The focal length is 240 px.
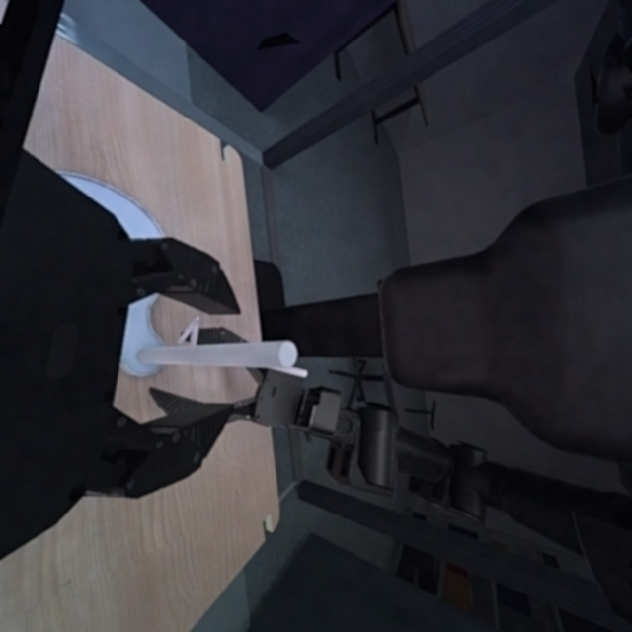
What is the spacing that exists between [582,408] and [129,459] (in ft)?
1.082

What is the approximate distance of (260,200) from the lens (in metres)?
1.423

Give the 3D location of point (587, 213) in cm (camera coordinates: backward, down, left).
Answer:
(-20.1, -8.7, -23.1)

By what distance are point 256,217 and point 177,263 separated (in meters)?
1.406

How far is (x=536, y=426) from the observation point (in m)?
0.233

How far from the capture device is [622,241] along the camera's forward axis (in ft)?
0.619

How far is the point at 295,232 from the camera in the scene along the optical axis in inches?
66.86

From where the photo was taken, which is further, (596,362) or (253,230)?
(253,230)

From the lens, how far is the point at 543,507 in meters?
0.331

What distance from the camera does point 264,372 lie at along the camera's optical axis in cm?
34.4

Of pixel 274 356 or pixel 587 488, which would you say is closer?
pixel 274 356

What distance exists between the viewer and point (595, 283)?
0.651 ft

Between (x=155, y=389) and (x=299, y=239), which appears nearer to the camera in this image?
(x=155, y=389)

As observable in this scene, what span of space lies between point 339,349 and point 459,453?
323mm

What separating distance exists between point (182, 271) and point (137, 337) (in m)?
0.257

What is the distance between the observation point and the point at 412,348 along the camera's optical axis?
31.2cm

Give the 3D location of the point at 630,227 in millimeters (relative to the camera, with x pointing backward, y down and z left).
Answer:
(-186, -70, -248)
